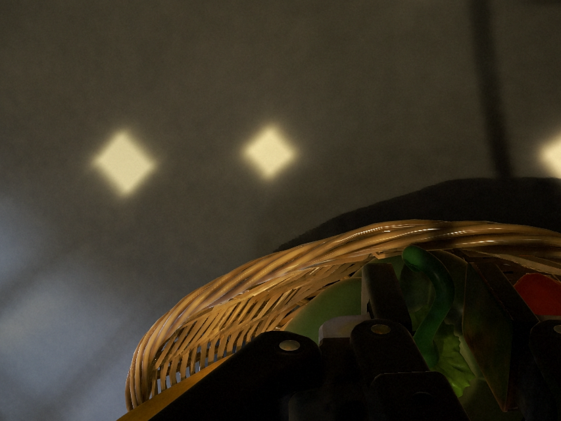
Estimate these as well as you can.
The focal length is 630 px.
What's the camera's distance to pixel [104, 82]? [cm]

26.4 centimetres.

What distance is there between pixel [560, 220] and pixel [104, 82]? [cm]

18.4 centimetres.

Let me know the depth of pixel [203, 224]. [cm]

27.7 centimetres.

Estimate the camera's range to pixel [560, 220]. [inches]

8.3 inches.

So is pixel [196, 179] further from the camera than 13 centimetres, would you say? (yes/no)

Yes.

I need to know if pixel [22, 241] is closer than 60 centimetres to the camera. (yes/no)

Yes.

